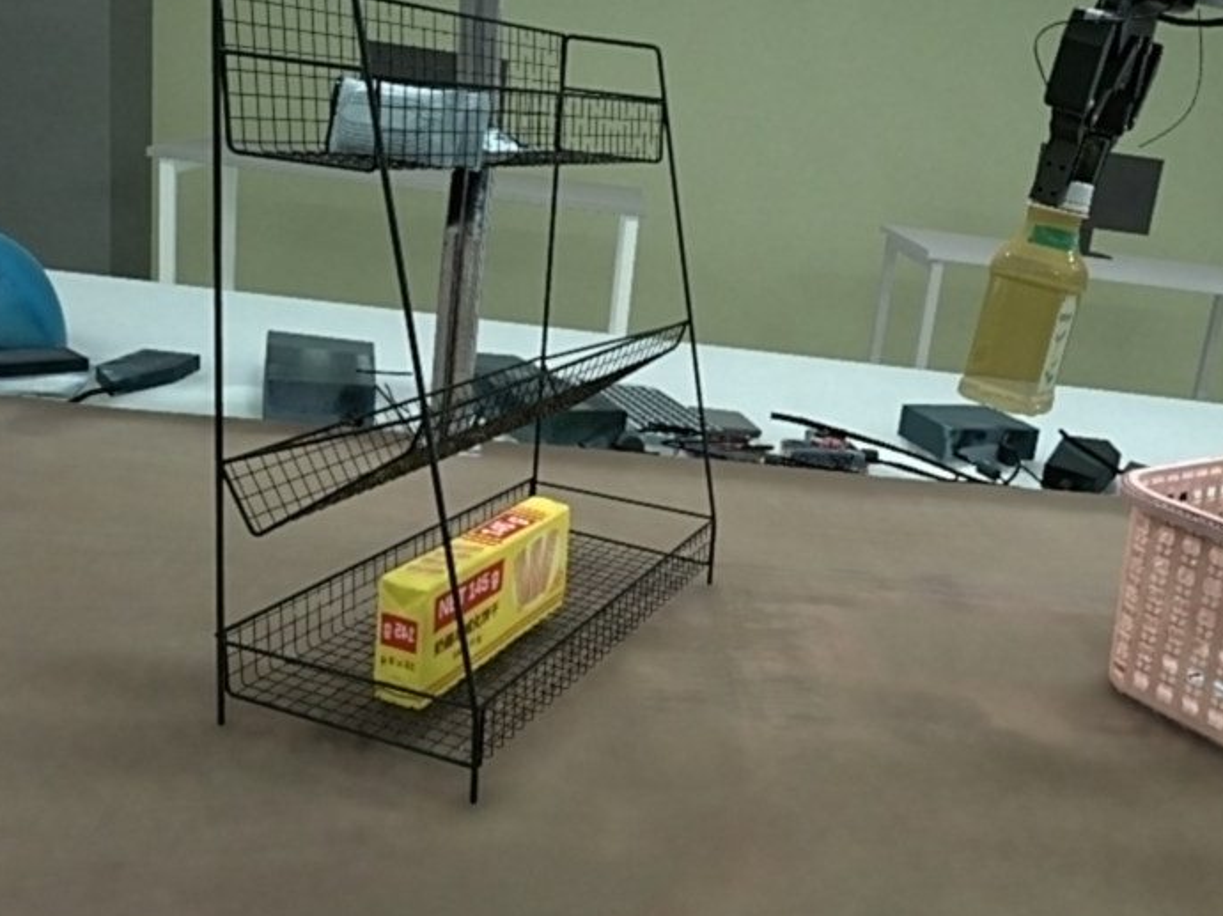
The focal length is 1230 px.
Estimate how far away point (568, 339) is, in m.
2.05
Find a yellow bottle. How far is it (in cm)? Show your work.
Location: (1012, 372)
Edge pixels: (985, 291), (1075, 317)
Size in the image = √((1075 − 985)² + (317 − 291)²) = 94 px
Real size ≈ 6.7 cm
Distance = focal length × real size / size in the image = 1230 × 6.7 / 94 = 87.7 cm
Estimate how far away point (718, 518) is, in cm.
125.2
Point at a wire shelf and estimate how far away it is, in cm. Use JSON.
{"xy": [530, 158], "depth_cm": 87.6}
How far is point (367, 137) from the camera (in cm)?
71.9
